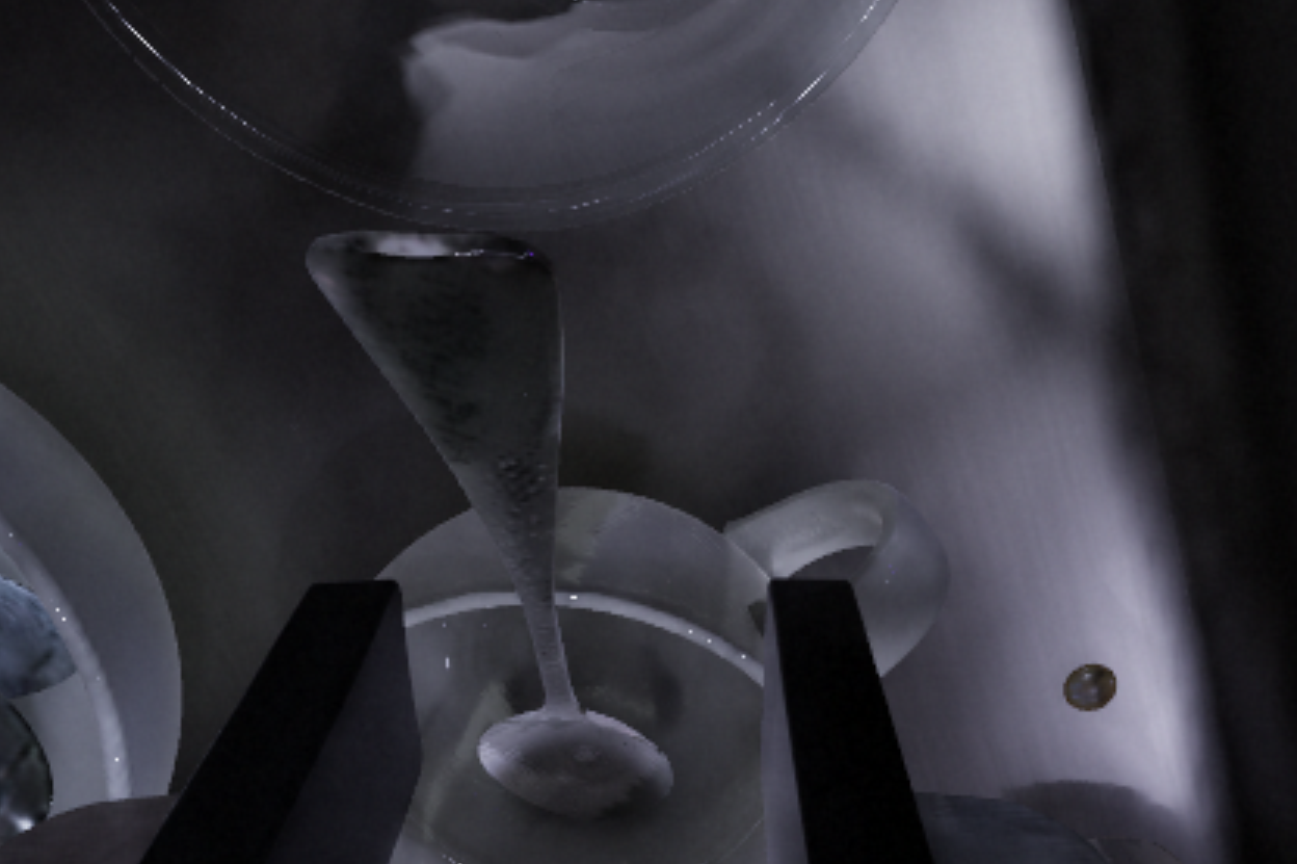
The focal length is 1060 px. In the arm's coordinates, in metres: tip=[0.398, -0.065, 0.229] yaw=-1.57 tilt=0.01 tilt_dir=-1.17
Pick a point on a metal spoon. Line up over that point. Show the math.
Metal spoon: at (459, 354)
Going straight down, the gripper lands at: (636, 304)
Gap right in the picture ≈ -0.012 m
Gap up in the picture ≈ 0.026 m (as if seen from straight overhead; perspective puts the point's pixel below the landing spot)
Picture right, in the arm's axes = (cos(yaw), sin(yaw)) = (cos(-1.57), sin(-1.57)) = (0.001, -1.000)
Picture up, in the arm's axes = (-sin(yaw), cos(yaw)) = (1.000, 0.001)
Move = gap right × picture right + gap up × picture up = -0.012 × (0.001, -1.000) + 0.026 × (1.000, 0.001) = (0.026, 0.012) m
New position = tip + move = (0.398, -0.065) + (0.026, 0.012) = (0.424, -0.053) m
Distance to move = √(0.026² + 0.012²) = 0.029 m
Lined up to begin with (within 0.02 m)? 0.029 ≥ 0.02, so no
